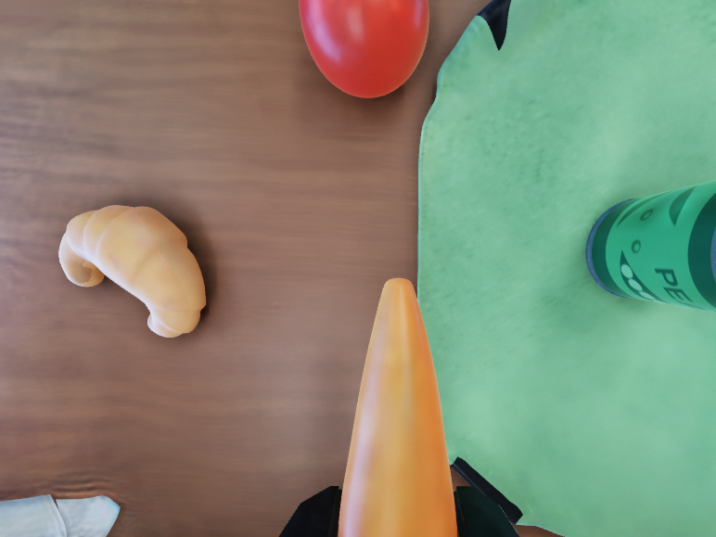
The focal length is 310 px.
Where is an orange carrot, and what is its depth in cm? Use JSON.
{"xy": [410, 523], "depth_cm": 6.0}
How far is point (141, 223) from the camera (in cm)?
12.2
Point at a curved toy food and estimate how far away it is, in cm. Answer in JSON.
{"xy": [107, 249], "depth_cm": 11.8}
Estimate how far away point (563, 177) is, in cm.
13.9
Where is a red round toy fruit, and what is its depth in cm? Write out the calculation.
Position in the image: (379, 17)
Endpoints: (300, 19), (429, 19)
Size in the image = 429 - 300 = 129 px
Real size ≈ 4.3 cm
Depth = focal length · real size / size in the image = 310 · 4.3 / 129 = 10.3 cm
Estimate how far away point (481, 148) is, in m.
0.137
